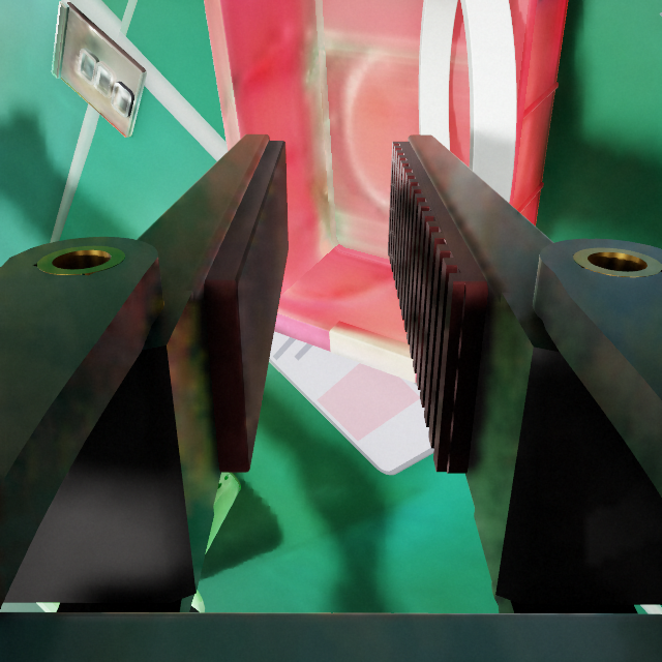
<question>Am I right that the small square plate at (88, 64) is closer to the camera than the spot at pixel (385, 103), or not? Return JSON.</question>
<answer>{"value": false}</answer>
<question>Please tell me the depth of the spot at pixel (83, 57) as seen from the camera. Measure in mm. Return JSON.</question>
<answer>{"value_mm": 306}</answer>
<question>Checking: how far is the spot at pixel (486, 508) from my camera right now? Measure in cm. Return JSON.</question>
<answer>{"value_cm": 6.0}</answer>
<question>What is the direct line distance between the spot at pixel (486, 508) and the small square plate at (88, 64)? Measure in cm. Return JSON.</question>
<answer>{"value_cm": 31.1}</answer>
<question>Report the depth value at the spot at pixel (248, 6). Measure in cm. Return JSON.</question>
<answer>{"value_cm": 20.2}</answer>
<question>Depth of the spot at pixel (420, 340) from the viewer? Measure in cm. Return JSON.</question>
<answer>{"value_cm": 8.2}</answer>
